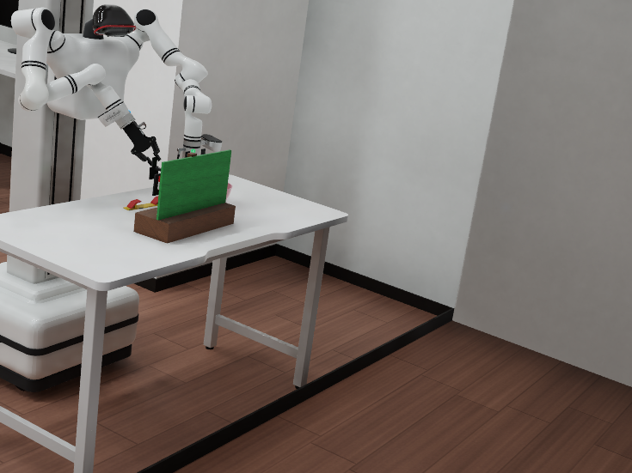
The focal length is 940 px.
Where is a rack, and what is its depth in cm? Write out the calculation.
Position in the image: (193, 188)
Opposite edges: (179, 158), (186, 237)
Size in pixels = sqrt((186 - 179)^2 + (237 - 158)^2) = 79 px
Real size ≈ 25.3 cm
Distance = focal length * real size / size in pixels = 940 * 25.3 / 79 = 301.0 cm
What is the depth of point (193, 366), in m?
3.743
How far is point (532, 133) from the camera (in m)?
4.322
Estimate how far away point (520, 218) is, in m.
4.423
